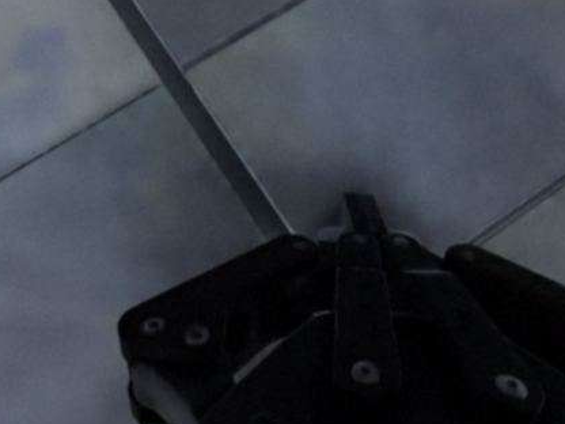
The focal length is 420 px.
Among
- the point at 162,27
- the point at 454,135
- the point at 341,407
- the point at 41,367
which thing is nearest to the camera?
the point at 341,407

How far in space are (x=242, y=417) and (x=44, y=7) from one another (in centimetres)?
22.3

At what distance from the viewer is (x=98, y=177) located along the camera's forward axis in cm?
18.1

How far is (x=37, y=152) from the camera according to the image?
0.19 metres

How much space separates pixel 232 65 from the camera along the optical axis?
19.8 centimetres

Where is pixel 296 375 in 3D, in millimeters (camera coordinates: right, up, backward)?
(3, -31, -79)

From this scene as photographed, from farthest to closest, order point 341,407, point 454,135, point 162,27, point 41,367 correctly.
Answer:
point 162,27, point 454,135, point 41,367, point 341,407

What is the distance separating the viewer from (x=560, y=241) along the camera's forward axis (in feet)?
0.55

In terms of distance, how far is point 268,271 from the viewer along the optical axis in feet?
0.35

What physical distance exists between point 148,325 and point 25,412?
112mm

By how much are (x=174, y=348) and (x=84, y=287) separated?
0.10 metres

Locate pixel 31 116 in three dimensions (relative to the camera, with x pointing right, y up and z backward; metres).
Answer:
(-0.115, 0.044, -0.195)

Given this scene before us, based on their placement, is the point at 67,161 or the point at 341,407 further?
the point at 67,161

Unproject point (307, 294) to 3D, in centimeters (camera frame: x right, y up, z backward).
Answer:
(0.7, -2.4, -12.2)

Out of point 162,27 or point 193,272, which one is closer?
point 193,272

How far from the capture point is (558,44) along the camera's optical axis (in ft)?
0.63

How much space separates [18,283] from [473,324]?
170 mm

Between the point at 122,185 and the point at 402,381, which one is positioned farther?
the point at 122,185

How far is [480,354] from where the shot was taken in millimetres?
79

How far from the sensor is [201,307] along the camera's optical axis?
0.09 metres

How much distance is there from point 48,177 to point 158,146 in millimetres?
49

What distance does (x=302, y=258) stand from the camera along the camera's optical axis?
11.5 centimetres

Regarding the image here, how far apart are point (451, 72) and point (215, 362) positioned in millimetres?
169
